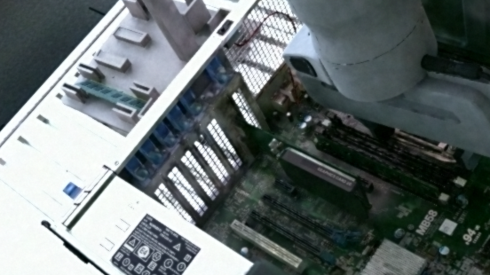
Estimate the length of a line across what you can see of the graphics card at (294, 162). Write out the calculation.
Real size: about 15.0 cm
Edges: (236, 131), (370, 203)
Size in pixels = sqrt((370 - 236)^2 + (203 - 131)^2) = 152 px
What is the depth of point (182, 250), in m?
0.502
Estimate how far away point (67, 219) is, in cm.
56.3
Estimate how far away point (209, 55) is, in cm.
60.6
